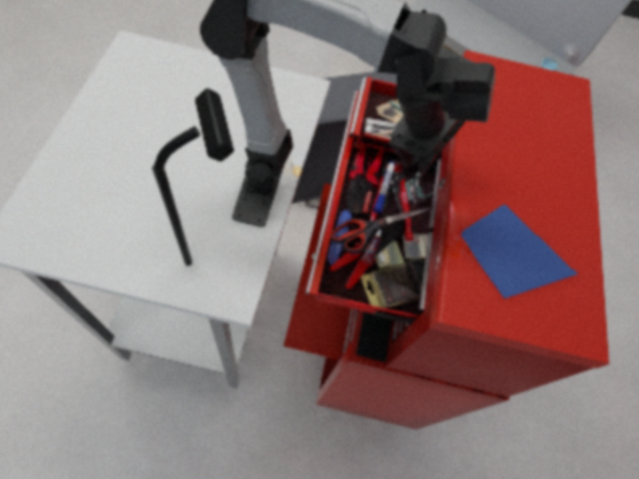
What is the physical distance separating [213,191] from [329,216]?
0.245 meters

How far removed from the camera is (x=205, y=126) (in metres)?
0.560

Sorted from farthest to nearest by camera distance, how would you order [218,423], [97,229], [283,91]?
[218,423], [283,91], [97,229]

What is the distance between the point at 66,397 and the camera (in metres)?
1.541

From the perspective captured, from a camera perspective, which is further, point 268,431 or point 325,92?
point 268,431

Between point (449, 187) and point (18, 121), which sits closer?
point (449, 187)

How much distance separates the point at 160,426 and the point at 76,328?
1.573ft

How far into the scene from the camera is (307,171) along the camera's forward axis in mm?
1841

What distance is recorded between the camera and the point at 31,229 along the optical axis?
2.813ft

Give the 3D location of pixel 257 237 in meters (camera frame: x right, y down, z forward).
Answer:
(-0.122, -0.003, 0.906)

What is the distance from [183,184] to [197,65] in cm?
33.6

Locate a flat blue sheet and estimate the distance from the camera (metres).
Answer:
[509, 257], 0.755 metres

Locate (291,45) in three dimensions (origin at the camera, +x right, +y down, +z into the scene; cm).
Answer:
(-15.0, -100.8, 245.9)

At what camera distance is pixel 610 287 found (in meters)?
1.999

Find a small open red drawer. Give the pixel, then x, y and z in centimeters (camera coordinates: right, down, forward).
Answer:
(375, 97), at (12.3, -31.4, 104.7)

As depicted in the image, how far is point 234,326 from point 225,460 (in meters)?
0.452

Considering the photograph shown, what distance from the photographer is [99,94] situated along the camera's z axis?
3.364 ft

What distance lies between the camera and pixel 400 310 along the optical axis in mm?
865

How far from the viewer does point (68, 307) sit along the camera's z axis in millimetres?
1117

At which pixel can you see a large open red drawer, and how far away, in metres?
[326,278], 0.878 metres

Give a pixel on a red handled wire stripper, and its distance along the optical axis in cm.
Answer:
(396, 183), 98.0 cm
